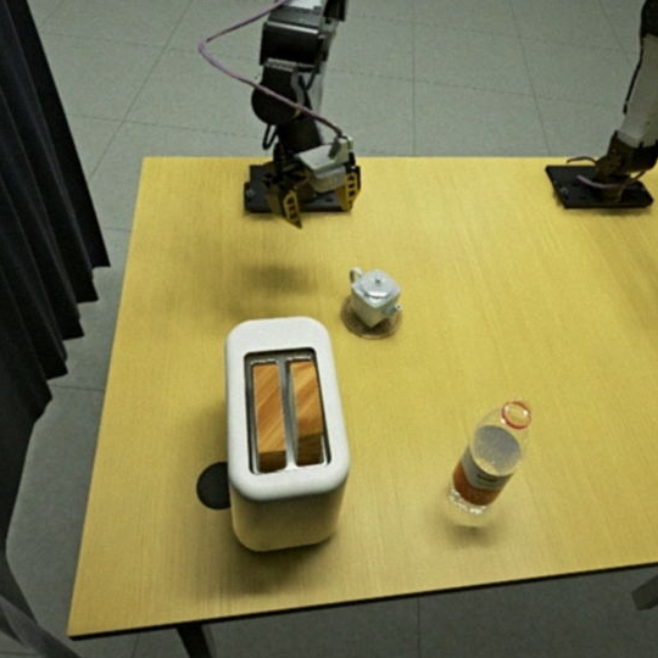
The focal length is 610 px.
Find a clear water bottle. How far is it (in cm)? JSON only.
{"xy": [496, 431], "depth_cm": 65.4}
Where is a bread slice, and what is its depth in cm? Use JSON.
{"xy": [267, 408], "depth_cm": 63.7}
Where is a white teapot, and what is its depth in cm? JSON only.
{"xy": [380, 305], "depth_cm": 91.1}
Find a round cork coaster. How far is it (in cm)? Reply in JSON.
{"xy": [364, 330], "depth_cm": 95.3}
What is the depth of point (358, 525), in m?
0.753
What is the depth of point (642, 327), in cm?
102.9
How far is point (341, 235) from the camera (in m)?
1.096
